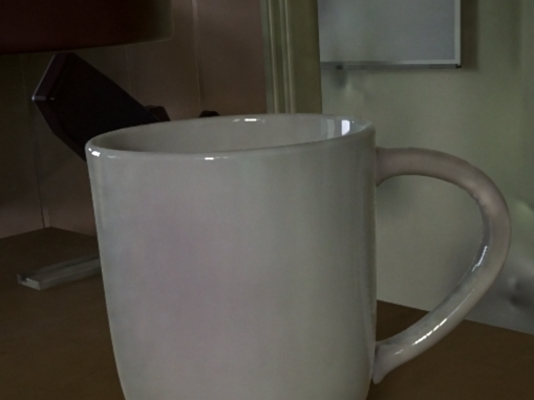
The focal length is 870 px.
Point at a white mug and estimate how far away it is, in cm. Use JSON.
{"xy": [223, 288], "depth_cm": 22.1}
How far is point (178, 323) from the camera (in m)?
0.23
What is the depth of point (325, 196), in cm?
22.3
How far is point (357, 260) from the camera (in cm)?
23.7
